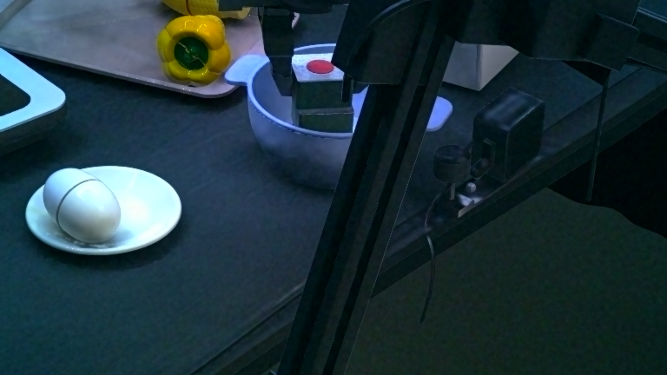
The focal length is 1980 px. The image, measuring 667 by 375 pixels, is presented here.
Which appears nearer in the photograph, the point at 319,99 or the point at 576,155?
the point at 319,99

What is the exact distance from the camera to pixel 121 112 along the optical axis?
1393 mm

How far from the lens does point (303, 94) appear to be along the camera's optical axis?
1.287 metres

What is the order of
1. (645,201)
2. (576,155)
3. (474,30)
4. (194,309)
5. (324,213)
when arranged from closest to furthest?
(474,30) < (194,309) < (324,213) < (576,155) < (645,201)

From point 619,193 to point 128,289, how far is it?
1065mm

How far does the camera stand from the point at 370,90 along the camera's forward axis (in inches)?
31.21

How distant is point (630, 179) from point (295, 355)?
1.375 metres

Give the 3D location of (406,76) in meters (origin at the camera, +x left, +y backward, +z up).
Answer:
(-0.029, -0.777, 0.044)

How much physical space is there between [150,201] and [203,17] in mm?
176

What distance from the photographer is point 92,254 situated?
1.230 metres

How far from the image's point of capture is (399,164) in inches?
31.58

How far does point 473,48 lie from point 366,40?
2.113 feet

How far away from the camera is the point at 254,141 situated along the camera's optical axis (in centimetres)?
136.4

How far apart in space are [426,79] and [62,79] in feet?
2.243

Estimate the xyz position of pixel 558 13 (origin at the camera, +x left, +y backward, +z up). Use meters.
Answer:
(-0.086, -0.758, 0.067)

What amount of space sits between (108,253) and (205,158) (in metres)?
0.140

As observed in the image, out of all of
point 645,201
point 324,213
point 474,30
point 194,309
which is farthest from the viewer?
point 645,201

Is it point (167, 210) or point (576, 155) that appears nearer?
point (167, 210)

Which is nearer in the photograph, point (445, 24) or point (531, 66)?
point (445, 24)

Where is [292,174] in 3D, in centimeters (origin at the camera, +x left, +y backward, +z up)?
(2.7, -131.4, 0.9)

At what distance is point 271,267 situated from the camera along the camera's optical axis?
1239 mm

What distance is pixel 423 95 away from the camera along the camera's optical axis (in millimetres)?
788

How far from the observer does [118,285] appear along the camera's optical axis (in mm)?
1221
